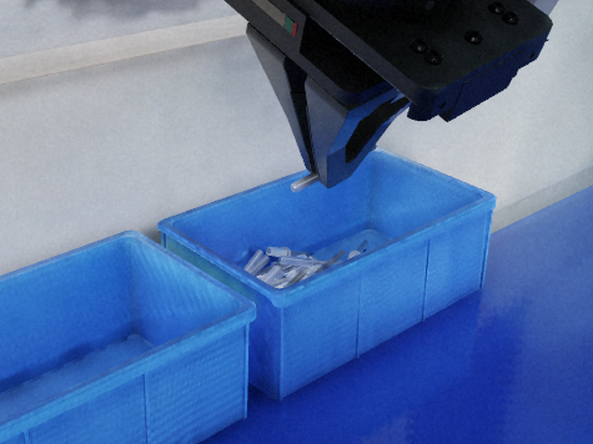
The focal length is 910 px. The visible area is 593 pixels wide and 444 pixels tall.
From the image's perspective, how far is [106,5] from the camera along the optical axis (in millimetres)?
377

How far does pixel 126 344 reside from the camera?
40.0 centimetres

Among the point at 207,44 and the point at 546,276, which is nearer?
the point at 207,44

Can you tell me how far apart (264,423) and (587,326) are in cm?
16.9

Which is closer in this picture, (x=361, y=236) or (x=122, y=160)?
(x=122, y=160)

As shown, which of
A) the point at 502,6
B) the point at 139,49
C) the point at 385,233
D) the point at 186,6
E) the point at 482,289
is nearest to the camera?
the point at 502,6

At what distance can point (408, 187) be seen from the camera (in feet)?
1.539

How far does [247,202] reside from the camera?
1.403ft

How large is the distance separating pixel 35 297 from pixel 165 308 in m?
0.053

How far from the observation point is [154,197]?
0.393m

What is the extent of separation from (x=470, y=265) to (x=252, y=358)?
12.6cm

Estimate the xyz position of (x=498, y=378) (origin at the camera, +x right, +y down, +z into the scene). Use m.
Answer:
(0.087, 0.068, 0.390)

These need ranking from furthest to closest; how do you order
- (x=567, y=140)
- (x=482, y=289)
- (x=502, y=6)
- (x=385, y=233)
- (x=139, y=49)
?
(x=567, y=140), (x=385, y=233), (x=482, y=289), (x=139, y=49), (x=502, y=6)

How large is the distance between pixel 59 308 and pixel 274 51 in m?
0.145

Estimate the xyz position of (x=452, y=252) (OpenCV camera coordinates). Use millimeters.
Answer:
(73, 14, 424)

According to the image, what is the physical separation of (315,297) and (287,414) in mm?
48

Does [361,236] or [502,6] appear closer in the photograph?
[502,6]

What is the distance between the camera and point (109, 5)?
0.378m

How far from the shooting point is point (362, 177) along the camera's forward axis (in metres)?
0.480

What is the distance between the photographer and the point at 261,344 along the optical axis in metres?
0.367

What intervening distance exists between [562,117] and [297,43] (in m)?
0.371

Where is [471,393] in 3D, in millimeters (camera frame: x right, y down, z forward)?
(74, 72, 381)

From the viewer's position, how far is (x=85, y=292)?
1.247 feet
